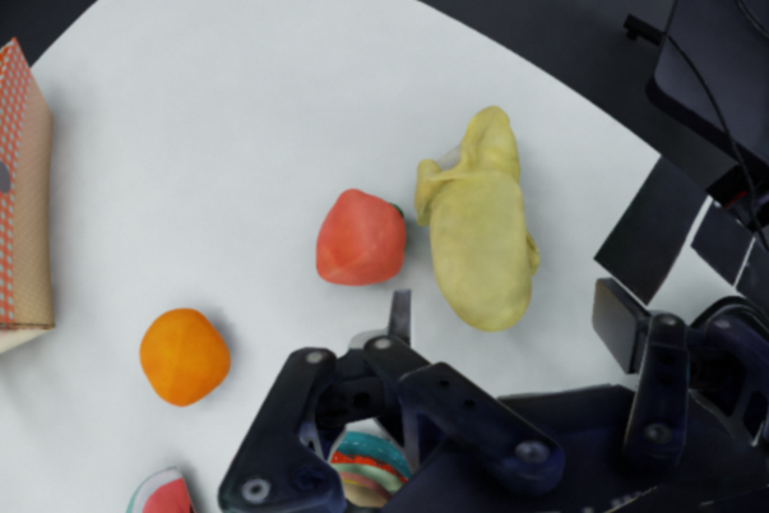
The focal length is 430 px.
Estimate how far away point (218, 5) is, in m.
0.35
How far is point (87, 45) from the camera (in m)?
0.36
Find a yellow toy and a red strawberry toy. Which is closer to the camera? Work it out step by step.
Yellow toy: pixel (498, 286), depth ≈ 19.1 cm
Red strawberry toy: pixel (344, 244), depth ≈ 21.9 cm
Depths: 19.1 < 21.9
Closer: yellow toy
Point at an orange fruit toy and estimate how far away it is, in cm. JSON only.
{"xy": [185, 343], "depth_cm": 21.6}
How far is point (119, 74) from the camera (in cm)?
33.4
